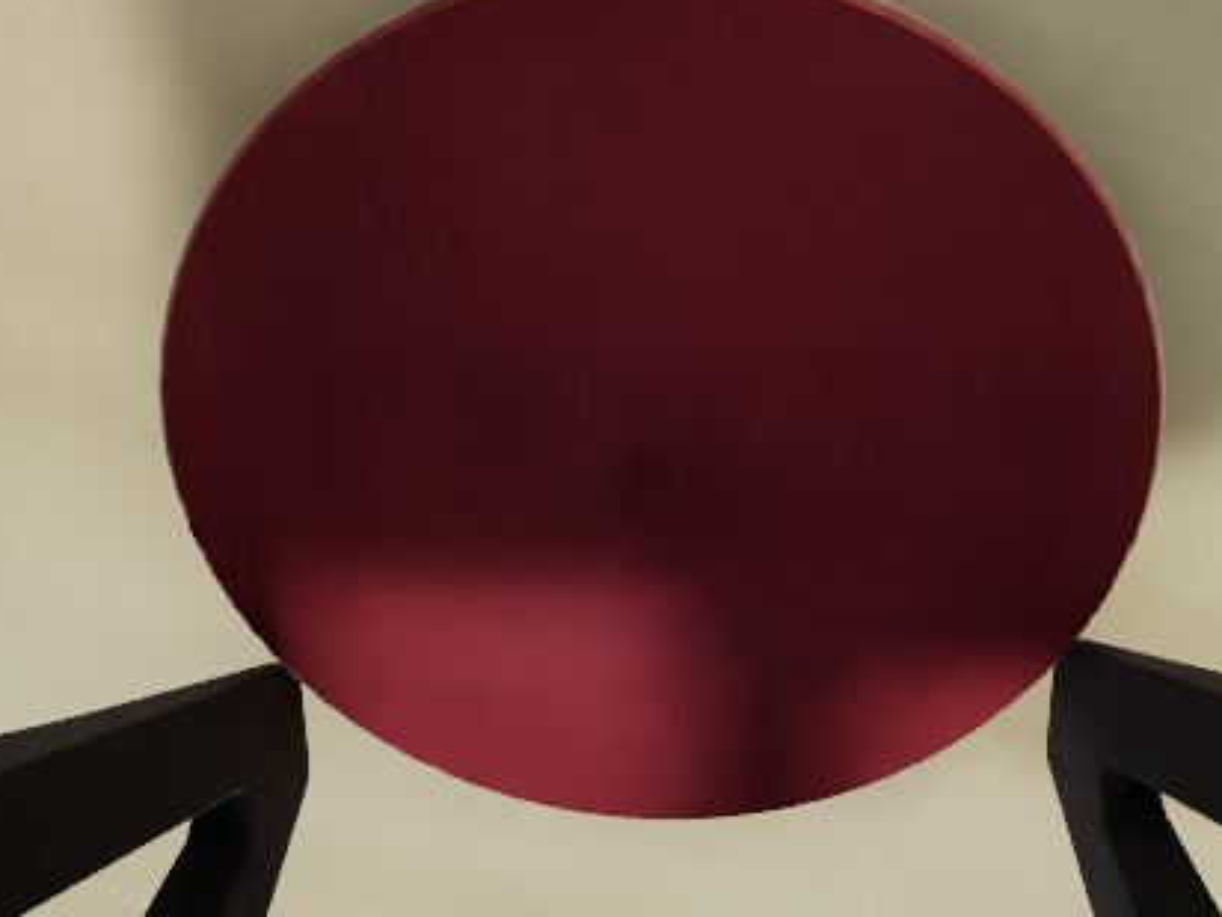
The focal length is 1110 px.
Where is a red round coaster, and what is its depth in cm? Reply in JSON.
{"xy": [520, 366], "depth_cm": 9.6}
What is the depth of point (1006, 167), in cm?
8.7
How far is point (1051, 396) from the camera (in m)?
0.097
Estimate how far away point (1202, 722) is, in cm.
8.4
